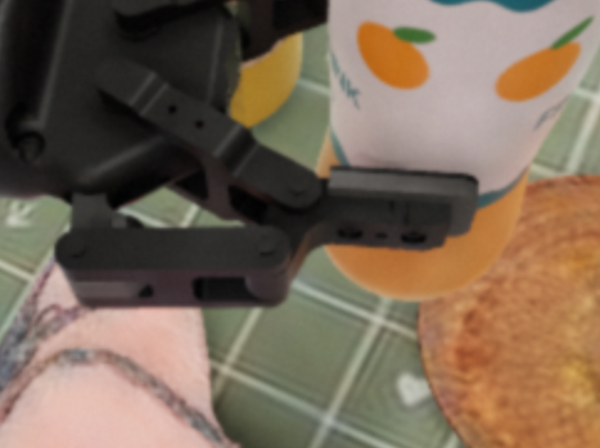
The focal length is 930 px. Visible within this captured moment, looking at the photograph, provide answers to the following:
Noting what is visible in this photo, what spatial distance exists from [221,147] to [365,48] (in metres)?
0.046

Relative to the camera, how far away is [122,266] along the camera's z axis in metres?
0.228

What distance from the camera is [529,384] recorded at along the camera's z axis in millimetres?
391

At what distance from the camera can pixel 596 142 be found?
0.454 metres

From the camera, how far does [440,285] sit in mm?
303

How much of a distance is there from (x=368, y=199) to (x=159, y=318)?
0.178 m

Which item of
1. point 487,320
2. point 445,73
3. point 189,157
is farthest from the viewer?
point 487,320

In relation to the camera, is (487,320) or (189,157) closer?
(189,157)

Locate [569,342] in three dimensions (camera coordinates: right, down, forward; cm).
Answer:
(10.9, 4.9, 40.0)

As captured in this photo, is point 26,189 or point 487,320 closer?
point 26,189

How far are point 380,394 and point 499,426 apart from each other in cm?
4.8

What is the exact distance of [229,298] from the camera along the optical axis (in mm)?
245

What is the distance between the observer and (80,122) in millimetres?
250

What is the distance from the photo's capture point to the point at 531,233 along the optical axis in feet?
1.391

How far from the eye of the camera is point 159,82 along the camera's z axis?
0.247 m

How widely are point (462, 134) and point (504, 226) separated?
0.234 feet

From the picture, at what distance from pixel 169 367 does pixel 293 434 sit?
5.9 cm

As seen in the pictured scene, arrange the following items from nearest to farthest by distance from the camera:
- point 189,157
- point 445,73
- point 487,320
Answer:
point 445,73 → point 189,157 → point 487,320

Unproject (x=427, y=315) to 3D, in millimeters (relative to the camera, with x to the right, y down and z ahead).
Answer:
(53, 39, 404)

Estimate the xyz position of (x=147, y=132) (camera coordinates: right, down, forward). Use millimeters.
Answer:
(-41, -25, 248)

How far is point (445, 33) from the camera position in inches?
7.76

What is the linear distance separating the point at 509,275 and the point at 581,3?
233mm
